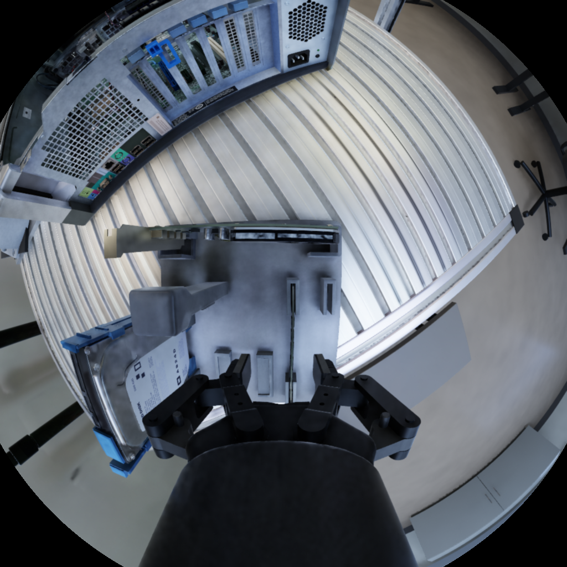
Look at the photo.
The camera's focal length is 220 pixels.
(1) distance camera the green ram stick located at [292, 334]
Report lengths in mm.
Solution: The camera sees the green ram stick located at [292, 334] at a depth of 212 millimeters.
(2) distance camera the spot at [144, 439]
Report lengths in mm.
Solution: The camera sees the spot at [144, 439] at a depth of 124 millimeters.
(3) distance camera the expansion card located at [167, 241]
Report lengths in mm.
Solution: The camera sees the expansion card located at [167, 241] at a depth of 186 millimeters.
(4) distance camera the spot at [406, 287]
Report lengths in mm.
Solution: The camera sees the spot at [406, 287] at a depth of 248 millimeters.
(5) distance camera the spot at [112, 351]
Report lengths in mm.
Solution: The camera sees the spot at [112, 351] at a depth of 111 millimeters.
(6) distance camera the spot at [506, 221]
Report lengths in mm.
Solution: The camera sees the spot at [506, 221] at a depth of 228 millimeters.
